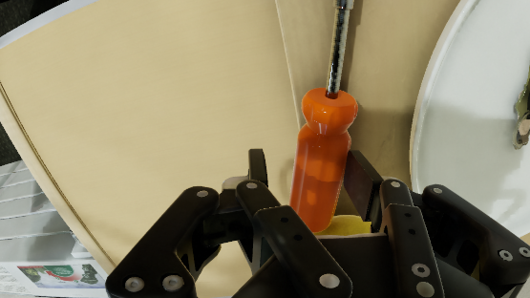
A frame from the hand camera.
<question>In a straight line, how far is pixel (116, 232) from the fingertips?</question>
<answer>21.4 cm</answer>
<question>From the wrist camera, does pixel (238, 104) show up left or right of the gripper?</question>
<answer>left</answer>
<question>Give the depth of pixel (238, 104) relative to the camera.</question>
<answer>21.6 cm</answer>
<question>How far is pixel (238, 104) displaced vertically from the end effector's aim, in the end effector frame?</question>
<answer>up 1.8 cm</answer>
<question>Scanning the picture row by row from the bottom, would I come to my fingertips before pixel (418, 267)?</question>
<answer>no</answer>
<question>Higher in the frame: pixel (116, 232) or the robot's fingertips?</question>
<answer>the robot's fingertips</answer>
